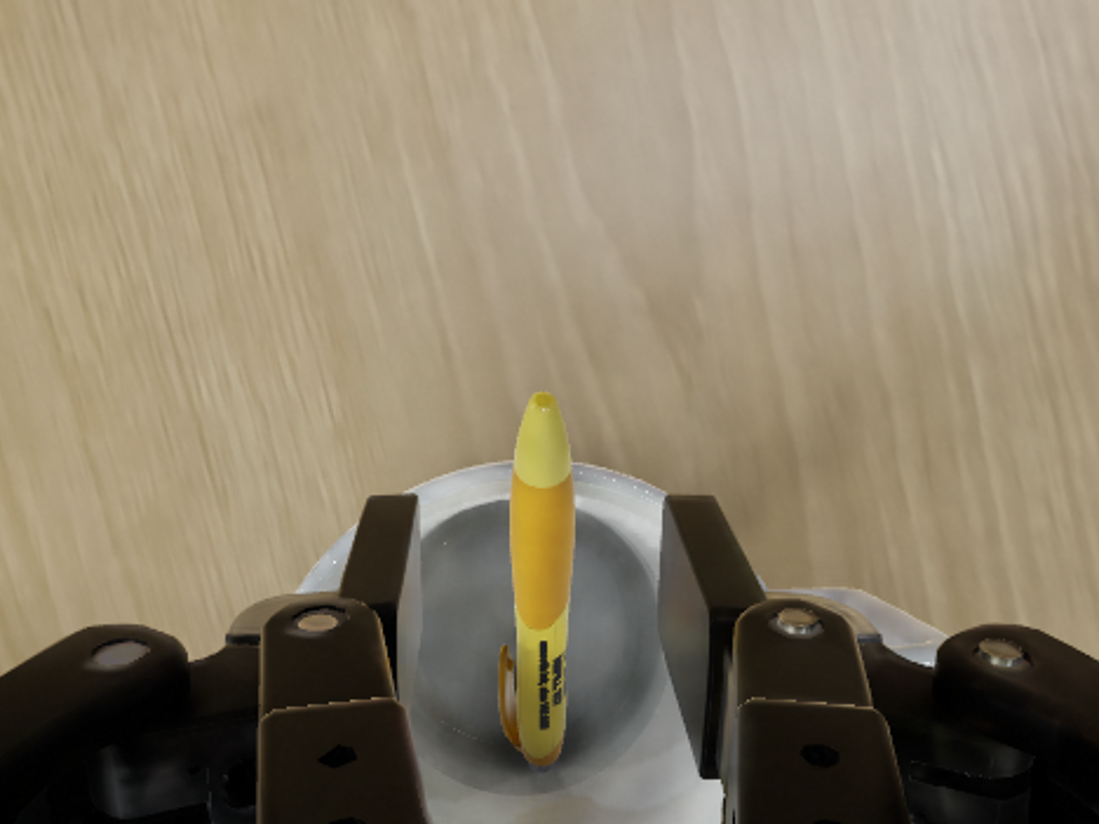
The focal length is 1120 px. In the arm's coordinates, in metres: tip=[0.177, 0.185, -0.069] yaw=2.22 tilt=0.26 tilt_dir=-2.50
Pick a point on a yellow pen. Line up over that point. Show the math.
Yellow pen: at (541, 674)
Where the gripper would land: (534, 534)
Offset right in the picture ≈ 0.003 m
Offset up in the picture ≈ -0.034 m
Picture right, in the arm's axes = (cos(yaw), sin(yaw)) = (cos(2.22), sin(2.22)) = (-0.605, 0.797)
Picture up, in the arm's axes = (-sin(yaw), cos(yaw)) = (-0.797, -0.605)
Move = offset right × picture right + offset up × picture up = 0.003 × (-0.605, 0.797) + (-0.034) × (-0.797, -0.605) = (0.025, 0.023) m
New position = tip + move = (0.177, 0.185) + (0.025, 0.023) = (0.202, 0.208) m
Length of the move = √(0.025² + 0.023²) = 0.034 m
Lined up before the move (within 0.02 m)? 0.034 ≥ 0.02, so no
